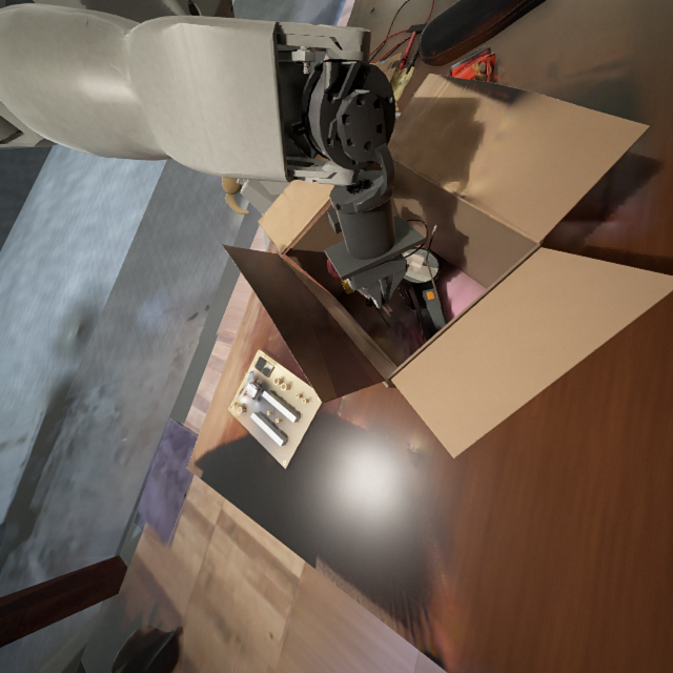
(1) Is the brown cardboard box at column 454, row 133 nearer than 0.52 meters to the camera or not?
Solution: yep
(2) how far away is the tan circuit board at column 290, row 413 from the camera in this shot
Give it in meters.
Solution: 0.523 meters
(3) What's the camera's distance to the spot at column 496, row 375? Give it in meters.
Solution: 0.209 meters
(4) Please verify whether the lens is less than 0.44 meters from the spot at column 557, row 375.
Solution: yep
